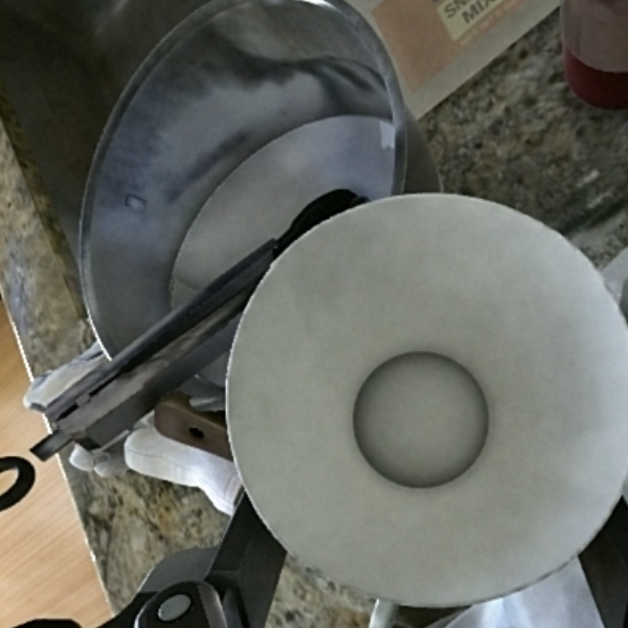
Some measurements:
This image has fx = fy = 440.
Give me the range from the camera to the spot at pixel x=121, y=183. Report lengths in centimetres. Estimated at 28.9 cm.
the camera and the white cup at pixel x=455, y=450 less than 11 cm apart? no
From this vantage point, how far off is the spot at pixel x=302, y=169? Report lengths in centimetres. 30.6 cm, roughly.
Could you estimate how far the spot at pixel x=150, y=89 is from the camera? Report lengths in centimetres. Approximately 27.4 cm.
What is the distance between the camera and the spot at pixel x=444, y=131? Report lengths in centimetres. Somewhere near 30.0 cm.
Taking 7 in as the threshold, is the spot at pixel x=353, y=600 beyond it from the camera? yes
